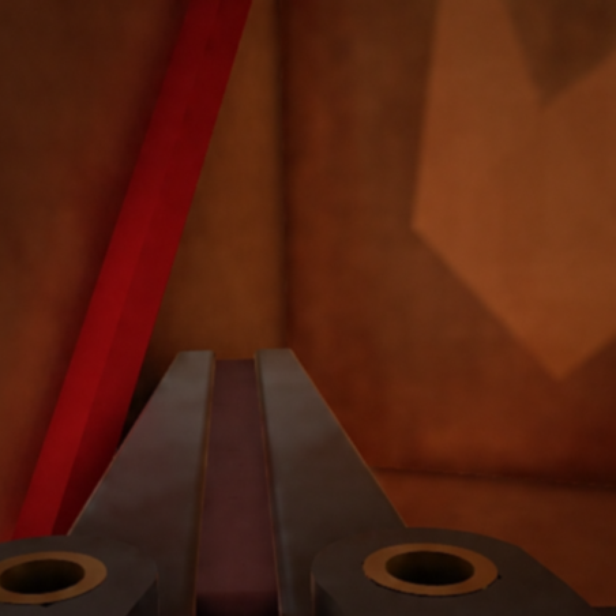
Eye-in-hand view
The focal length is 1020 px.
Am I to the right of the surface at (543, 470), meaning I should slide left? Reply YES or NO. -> NO
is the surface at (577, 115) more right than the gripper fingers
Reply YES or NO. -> YES
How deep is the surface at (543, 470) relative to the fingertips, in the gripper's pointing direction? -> ~2.6 centimetres
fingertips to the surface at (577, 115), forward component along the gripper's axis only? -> ~2.7 centimetres
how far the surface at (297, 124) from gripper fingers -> ~5.8 centimetres
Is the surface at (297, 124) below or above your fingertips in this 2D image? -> above
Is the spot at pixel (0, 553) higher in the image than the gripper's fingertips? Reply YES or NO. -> NO
